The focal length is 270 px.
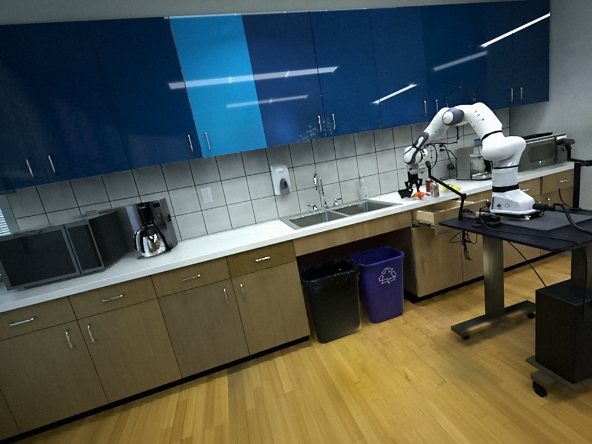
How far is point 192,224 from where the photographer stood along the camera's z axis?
7.076 feet

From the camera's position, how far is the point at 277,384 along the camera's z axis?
164.9 cm

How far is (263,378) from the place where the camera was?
1.717 m

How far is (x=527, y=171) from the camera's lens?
2.379m

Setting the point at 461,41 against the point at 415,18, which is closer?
the point at 415,18

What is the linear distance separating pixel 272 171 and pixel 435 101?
56.30 inches

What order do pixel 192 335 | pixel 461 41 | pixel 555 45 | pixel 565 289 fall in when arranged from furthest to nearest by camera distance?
pixel 555 45 → pixel 461 41 → pixel 192 335 → pixel 565 289

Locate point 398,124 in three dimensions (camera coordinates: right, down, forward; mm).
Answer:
(801, -761, 2102)

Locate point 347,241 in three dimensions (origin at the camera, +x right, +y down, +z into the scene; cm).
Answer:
(35.8, 13.9, 188.2)

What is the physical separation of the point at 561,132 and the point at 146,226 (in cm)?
357.1

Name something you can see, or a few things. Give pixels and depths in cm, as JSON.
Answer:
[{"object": "cupboard door", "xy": [536, 63], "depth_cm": 236.7}, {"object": "low cabinet door", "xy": [214, 312], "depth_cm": 170.3}]

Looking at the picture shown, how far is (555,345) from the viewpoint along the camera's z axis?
121.9 cm

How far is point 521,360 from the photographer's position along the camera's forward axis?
1.498 meters

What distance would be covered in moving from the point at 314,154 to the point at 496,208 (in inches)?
53.96

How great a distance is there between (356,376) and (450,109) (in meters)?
1.661

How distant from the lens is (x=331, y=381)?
159.2cm

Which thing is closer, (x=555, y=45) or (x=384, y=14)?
(x=384, y=14)

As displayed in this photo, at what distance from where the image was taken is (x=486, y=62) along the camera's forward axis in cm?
223.1
